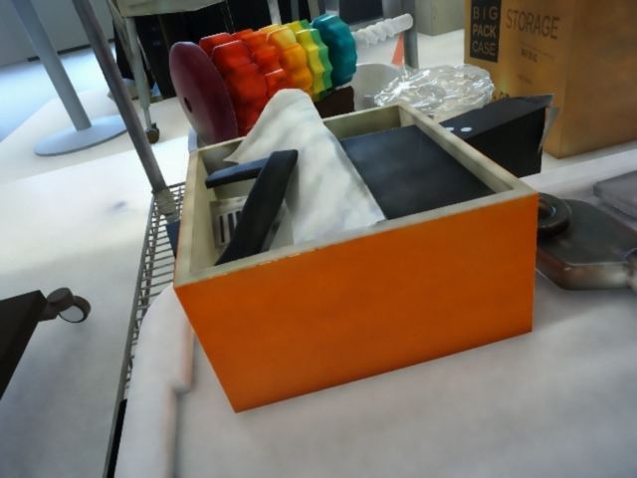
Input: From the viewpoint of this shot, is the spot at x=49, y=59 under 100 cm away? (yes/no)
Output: No
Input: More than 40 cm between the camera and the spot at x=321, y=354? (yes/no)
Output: No
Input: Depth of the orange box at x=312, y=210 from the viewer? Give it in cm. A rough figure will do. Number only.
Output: 19
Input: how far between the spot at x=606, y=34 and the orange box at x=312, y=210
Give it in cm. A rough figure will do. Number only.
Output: 86
